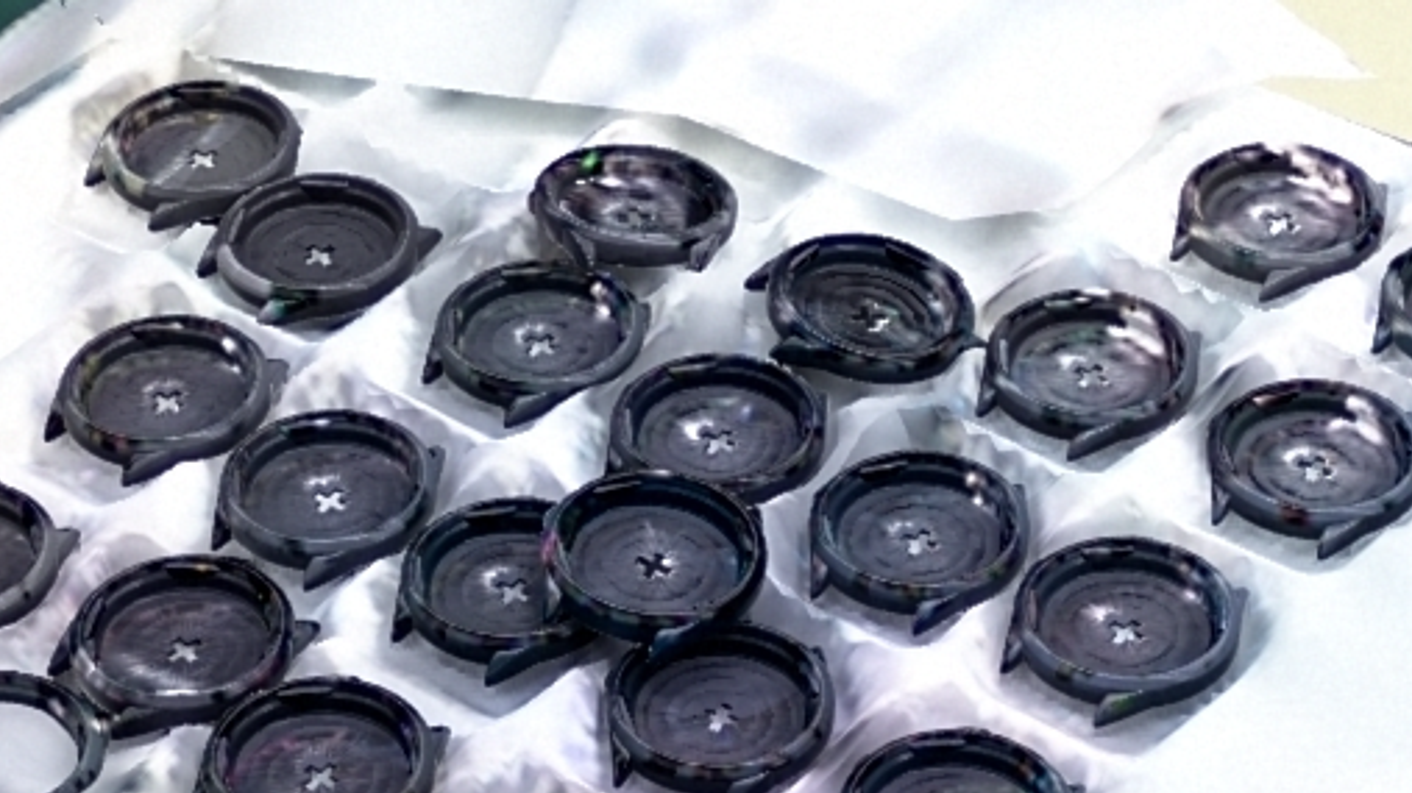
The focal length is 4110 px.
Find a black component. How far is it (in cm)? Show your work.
Position in the image: (692, 201)
Opposite edges: (529, 210), (737, 205)
Span in pixels = √((737 − 529)² + (210 − 205)²) = 208 px
Actual span ≈ 4.7 cm
Depth = focal length × actual span / span in pixels = 4110 × 4.7 / 208 = 92.9 cm
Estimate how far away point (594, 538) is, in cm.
84.9
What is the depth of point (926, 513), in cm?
87.2
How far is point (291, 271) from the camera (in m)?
0.929
